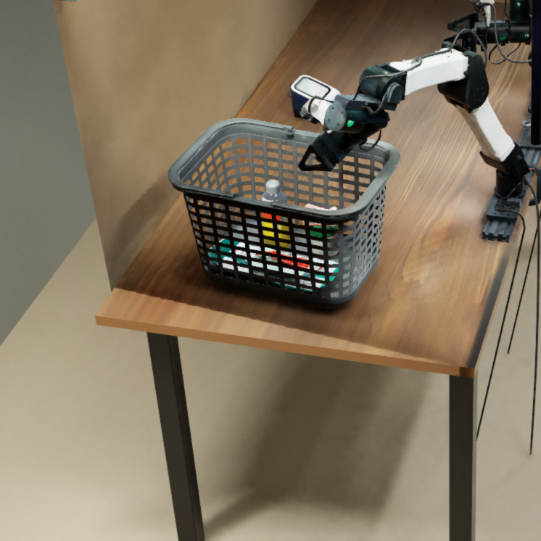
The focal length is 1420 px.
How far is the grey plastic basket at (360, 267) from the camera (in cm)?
296.9
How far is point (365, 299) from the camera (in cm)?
299.3
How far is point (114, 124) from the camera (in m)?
2.989
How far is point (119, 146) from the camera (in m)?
3.027
